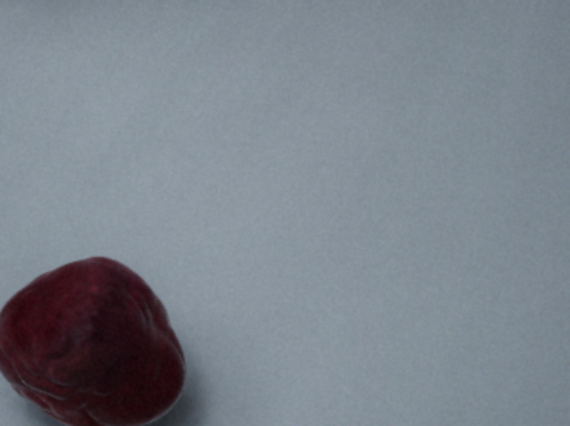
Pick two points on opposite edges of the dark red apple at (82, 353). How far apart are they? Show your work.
True size ~ 7.4 cm
Edge pixels: (10, 385), (169, 317)
Apparent size = sqrt((169 - 10)**2 + (385 - 317)**2) = 173 px
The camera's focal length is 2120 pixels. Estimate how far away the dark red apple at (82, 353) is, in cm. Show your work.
Distance from the camera = focal length * true size / apparent size = 2120 * 7.4 / 173 = 90.7 cm
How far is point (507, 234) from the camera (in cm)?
101.3
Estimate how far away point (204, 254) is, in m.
1.008
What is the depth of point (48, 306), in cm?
89.6
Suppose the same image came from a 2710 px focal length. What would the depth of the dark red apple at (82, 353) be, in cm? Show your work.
Distance from the camera = focal length * true size / apparent size = 2710 * 7.4 / 173 = 115.9 cm
